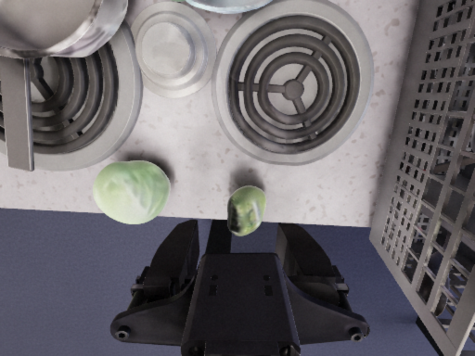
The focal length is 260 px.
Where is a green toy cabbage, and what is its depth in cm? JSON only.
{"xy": [126, 182], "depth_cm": 17.6}
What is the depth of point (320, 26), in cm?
17.5
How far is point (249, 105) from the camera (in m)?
0.194
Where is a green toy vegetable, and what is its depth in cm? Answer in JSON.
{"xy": [252, 206], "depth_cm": 19.8}
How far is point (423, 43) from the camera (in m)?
0.174
